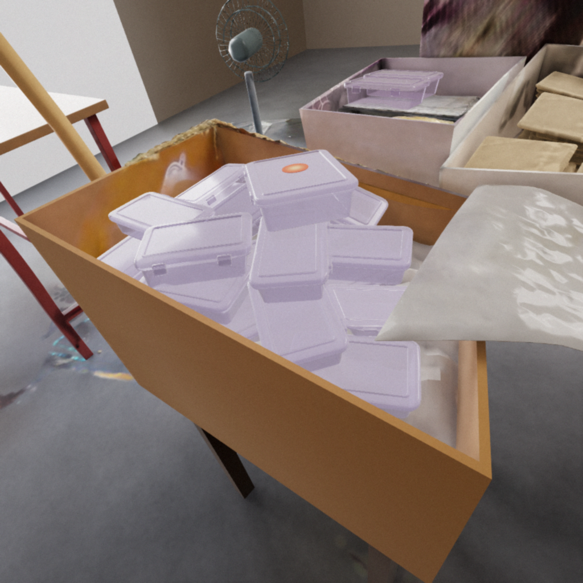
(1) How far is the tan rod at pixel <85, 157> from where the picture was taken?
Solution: From where the picture was taken, the tan rod at pixel <85, 157> is about 33.7 inches away.
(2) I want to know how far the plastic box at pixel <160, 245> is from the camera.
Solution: The picture puts the plastic box at pixel <160, 245> at a depth of 14.2 inches.
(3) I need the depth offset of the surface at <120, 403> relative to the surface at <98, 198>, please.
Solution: Behind the surface at <98, 198>, at a greater camera distance, sits the surface at <120, 403>, by 29.1 inches.
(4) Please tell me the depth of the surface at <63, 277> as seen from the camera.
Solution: The picture puts the surface at <63, 277> at a depth of 17.9 inches.
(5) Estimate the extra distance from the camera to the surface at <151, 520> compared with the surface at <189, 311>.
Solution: The distance from the camera to the surface at <151, 520> exceeds that to the surface at <189, 311> by 25.0 inches.
